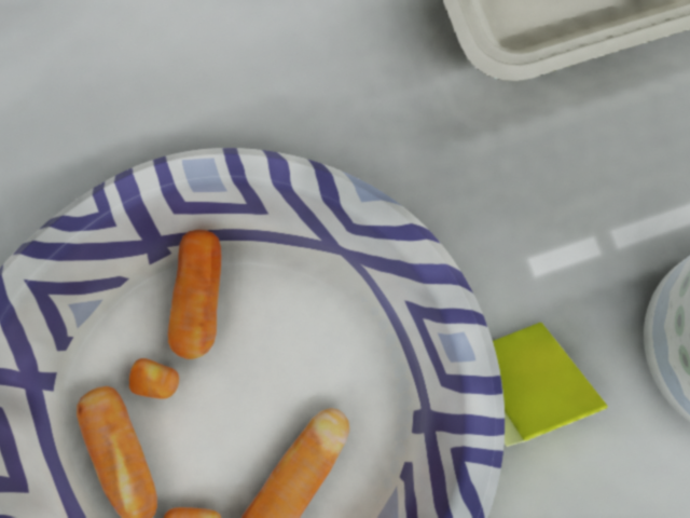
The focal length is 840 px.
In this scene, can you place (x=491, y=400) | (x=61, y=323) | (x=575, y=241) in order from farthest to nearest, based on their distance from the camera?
(x=575, y=241) → (x=61, y=323) → (x=491, y=400)

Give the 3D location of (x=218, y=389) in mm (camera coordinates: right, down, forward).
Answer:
(-40, 41, 263)

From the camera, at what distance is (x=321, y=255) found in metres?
0.261

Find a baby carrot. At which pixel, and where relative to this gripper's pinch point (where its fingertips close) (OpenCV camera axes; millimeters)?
(197, 295), offset (-43, -8, 150)

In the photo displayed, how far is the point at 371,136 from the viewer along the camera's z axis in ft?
0.915

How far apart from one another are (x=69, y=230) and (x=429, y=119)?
0.120 metres

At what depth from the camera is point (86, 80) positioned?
0.282 m

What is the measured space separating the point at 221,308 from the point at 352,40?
3.94 inches

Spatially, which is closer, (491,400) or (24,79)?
(491,400)

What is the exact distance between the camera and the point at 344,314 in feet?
0.876

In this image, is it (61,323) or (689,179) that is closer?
(61,323)

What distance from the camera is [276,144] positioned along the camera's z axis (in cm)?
27.8

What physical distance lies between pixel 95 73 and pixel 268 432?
0.434 feet

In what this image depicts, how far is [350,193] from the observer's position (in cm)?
23.5

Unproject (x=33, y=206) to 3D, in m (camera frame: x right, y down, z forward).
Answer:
(-0.101, -0.017, 0.275)

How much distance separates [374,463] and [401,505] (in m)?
0.020

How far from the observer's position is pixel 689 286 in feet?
0.738

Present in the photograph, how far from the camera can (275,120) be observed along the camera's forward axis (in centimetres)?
28.0
